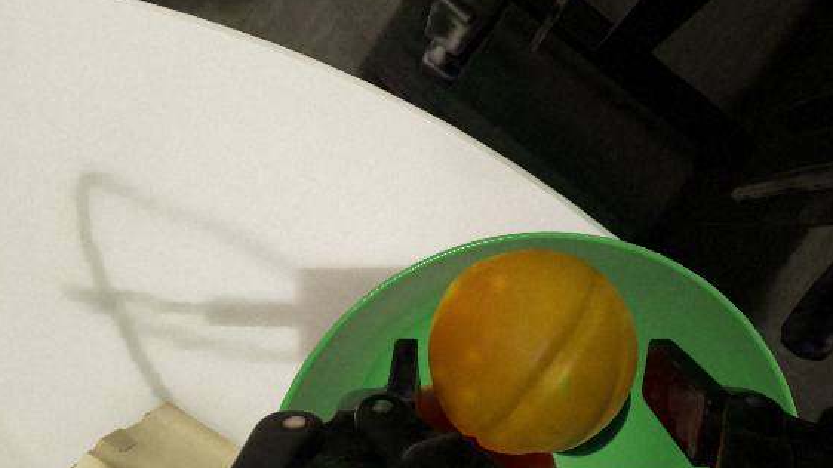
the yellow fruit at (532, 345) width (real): 5.7 cm
